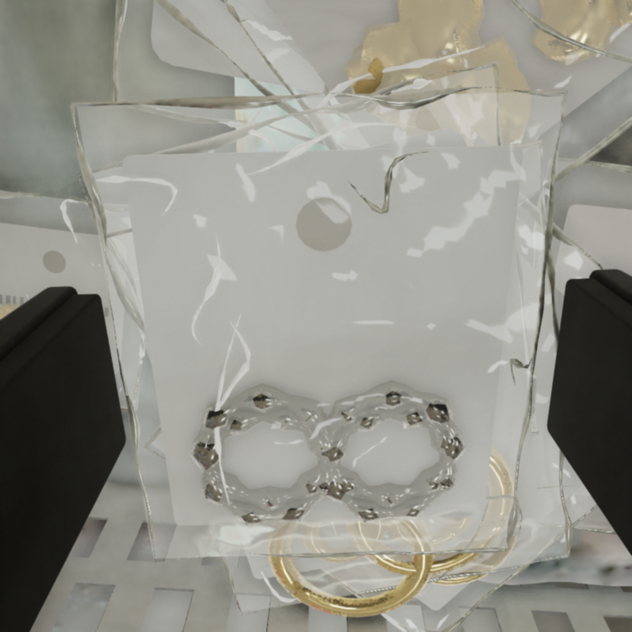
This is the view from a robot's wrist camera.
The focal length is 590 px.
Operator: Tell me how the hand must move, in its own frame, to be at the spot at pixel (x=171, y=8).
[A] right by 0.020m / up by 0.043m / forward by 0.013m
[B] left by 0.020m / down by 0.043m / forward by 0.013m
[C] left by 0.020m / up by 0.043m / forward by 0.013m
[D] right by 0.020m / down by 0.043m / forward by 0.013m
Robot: C
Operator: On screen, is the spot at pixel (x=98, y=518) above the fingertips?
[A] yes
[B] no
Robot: B
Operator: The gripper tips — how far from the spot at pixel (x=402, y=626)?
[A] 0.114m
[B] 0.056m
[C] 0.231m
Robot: B
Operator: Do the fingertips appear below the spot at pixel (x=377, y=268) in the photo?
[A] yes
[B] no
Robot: A
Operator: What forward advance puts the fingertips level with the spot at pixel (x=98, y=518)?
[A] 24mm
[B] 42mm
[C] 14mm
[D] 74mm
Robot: A
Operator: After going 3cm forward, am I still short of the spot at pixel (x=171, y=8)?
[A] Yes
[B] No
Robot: B
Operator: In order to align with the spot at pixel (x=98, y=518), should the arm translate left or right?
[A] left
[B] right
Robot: A
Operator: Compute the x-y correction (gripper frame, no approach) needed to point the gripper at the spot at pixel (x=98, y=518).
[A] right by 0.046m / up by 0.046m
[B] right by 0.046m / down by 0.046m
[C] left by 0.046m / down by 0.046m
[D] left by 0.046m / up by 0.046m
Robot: C
